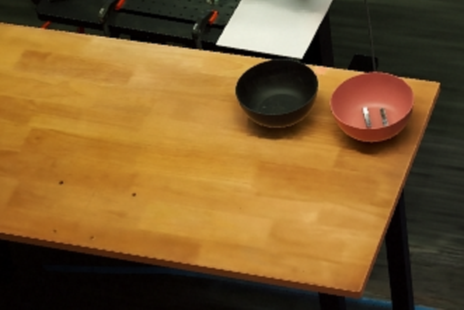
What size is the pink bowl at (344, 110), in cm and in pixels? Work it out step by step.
Real span ≈ 16.6 cm
Edge pixels: (331, 107), (413, 107)
Span in the image = 413 - 331 = 82 px
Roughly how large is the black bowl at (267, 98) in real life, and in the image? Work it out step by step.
Real span ≈ 16.7 cm
Edge pixels: (235, 93), (316, 93)
Span in the image = 316 - 235 = 81 px
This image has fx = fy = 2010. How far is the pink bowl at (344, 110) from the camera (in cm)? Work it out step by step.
Distance = focal length * real span / span in the image = 2010 * 16.6 / 82 = 406.9 cm
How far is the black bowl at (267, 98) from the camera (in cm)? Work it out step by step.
Distance = focal length * real span / span in the image = 2010 * 16.7 / 81 = 414.4 cm
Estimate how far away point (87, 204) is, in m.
4.016
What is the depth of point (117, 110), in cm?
422.1
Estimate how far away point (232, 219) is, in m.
3.942
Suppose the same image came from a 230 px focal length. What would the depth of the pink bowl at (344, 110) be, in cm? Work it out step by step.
Distance = focal length * real span / span in the image = 230 * 16.6 / 82 = 46.6 cm
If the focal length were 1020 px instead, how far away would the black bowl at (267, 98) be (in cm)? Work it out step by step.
Distance = focal length * real span / span in the image = 1020 * 16.7 / 81 = 210.3 cm
